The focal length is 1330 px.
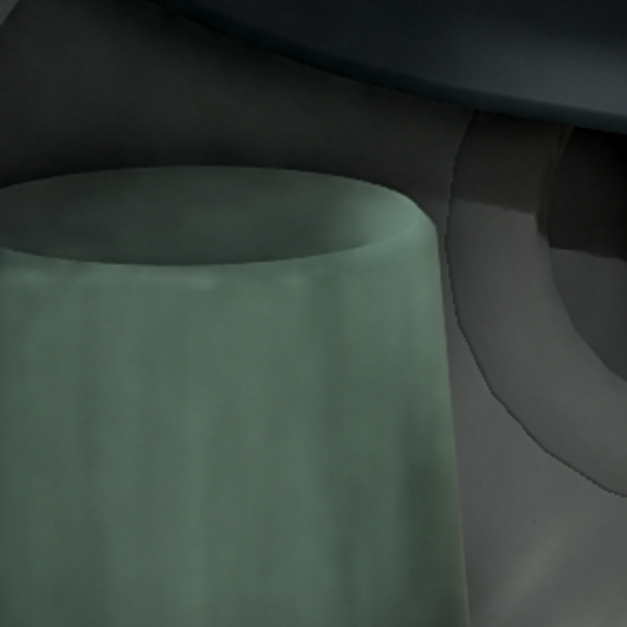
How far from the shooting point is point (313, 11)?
15.1cm

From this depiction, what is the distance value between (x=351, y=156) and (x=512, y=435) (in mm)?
46

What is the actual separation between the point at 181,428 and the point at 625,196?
79mm

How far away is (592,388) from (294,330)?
7.1 cm

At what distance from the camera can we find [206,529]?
4.91 inches

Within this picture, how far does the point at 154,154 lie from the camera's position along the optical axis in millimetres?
173

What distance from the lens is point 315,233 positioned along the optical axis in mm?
135

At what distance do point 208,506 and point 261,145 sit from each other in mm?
62

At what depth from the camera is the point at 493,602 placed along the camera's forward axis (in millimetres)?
197

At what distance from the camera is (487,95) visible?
0.501 ft

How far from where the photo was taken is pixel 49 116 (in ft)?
0.56

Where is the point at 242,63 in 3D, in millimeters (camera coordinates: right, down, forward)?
(-9, -31, 167)

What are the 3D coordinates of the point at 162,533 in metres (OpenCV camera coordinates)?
(-0.014, 0.021, 0.124)

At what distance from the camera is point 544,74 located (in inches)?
6.03
